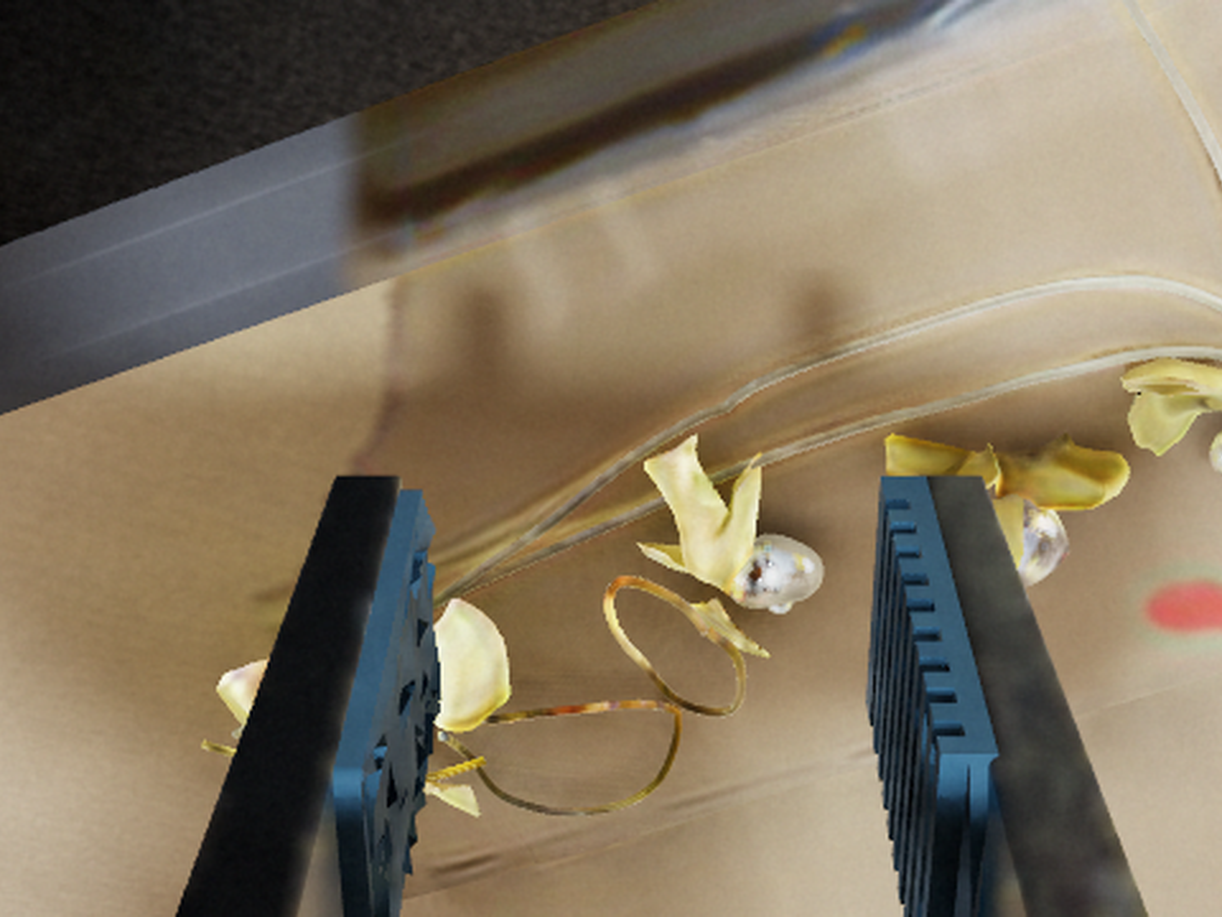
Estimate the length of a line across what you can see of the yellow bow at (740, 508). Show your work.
Physical span ≈ 2.3 cm
Edges: (703, 580), (761, 468)
Span in the image = √((761 − 703)² + (580 − 468)²) = 126 px
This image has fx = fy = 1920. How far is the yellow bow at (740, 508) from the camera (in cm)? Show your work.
Distance from the camera = focal length × physical span ÷ span in the image = 1920 × 2.3 ÷ 126 = 35.0 cm
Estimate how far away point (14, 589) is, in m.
0.352
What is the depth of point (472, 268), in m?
0.301
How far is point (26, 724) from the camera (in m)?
0.385
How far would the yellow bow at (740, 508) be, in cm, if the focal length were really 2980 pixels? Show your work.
Distance from the camera = focal length × physical span ÷ span in the image = 2980 × 2.3 ÷ 126 = 54.4 cm
